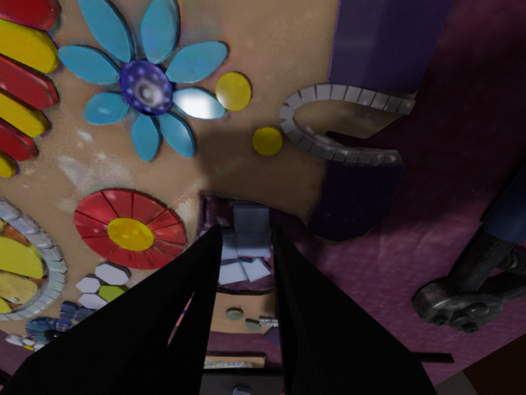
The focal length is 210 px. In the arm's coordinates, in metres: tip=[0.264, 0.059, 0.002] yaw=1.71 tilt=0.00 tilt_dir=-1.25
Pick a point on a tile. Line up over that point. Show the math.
Tile: at (246, 213)
Going straight down, the gripper lands at: (248, 223)
Error right in the picture ≈ -0.001 m
Error up in the picture ≈ 0.007 m
Picture right, in the arm's axes = (cos(yaw), sin(yaw)) = (cos(1.71), sin(1.71)) = (-0.139, 0.990)
Picture up, in the arm's axes = (-sin(yaw), cos(yaw)) = (-0.990, -0.139)
Move = error right × picture right + error up × picture up = -0.001 × (-0.139, 0.990) + 0.007 × (-0.990, -0.139) = (-0.007, -0.002) m
Goal = tip + move = (0.264, 0.059) + (-0.007, -0.002) = (0.257, 0.057) m
Distance to move = √((-0.007)² + (-0.002)²) = 0.007 m
Lined up before the move (within 0.02 m)? 0.007 < 0.02, so yes
